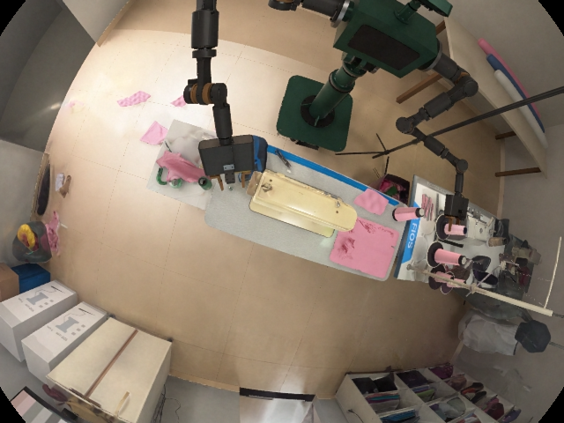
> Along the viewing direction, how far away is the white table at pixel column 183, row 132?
Approx. 89.6 cm.
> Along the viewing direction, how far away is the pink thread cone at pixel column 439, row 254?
Approx. 83.1 cm.
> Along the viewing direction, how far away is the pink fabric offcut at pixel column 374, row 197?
Approx. 99.6 cm.
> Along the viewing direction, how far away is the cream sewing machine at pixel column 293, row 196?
Approx. 71.6 cm.
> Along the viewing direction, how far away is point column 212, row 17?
Approx. 34.2 cm.
